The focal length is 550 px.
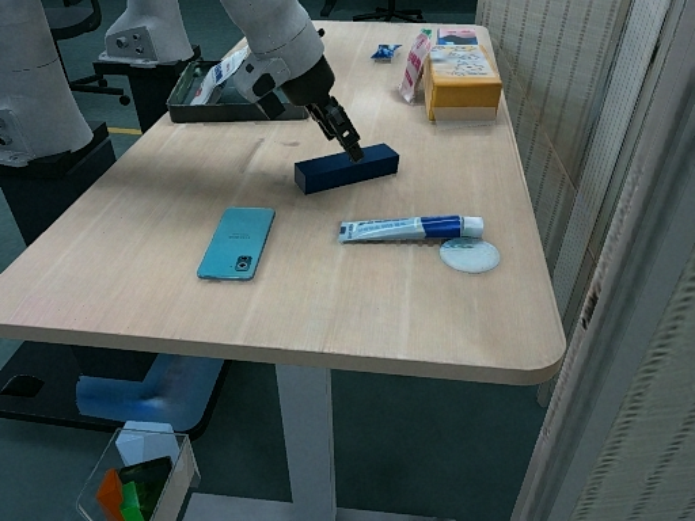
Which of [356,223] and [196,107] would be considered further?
[196,107]

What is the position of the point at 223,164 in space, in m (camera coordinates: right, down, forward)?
(-0.210, -0.162, 0.936)

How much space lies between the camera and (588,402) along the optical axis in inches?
19.98

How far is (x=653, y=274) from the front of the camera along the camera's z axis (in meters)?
0.408

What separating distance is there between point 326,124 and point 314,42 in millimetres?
116

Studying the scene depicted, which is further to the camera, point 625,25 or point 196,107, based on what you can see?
point 625,25

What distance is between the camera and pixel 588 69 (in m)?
1.454

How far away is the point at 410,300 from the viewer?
2.140 feet

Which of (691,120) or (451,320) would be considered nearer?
(691,120)

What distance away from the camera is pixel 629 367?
46.9 cm

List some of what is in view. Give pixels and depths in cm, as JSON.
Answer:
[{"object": "pale round disc", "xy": [458, 253], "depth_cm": 72.3}, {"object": "light blue phone", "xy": [247, 246], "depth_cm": 72.9}, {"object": "yellow box", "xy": [448, 97], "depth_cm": 104.0}, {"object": "dark blue box", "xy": [325, 168], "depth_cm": 84.9}]

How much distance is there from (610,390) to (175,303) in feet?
1.537

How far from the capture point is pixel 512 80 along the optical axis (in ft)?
5.481

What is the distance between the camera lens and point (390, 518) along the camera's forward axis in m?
1.186

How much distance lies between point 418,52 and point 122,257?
28.38 inches

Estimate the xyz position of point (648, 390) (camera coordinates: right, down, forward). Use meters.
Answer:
(0.269, 0.116, 0.495)

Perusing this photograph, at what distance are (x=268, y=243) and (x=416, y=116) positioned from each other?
50.0cm

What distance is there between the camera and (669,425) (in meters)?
0.530
